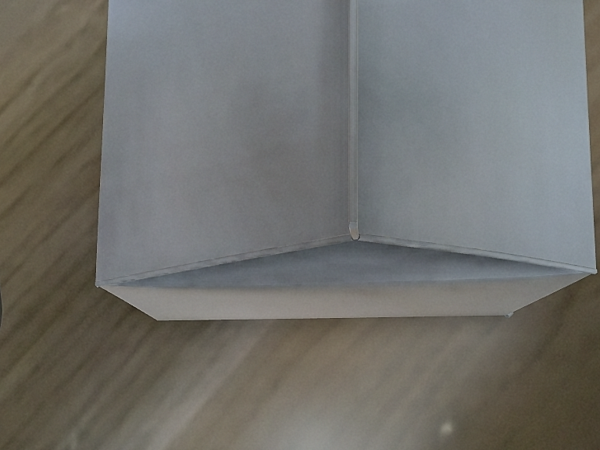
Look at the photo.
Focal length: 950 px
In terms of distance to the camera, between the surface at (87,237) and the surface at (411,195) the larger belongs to the surface at (87,237).
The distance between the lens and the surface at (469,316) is 8.5 inches.
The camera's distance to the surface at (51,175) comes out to 8.6 inches.
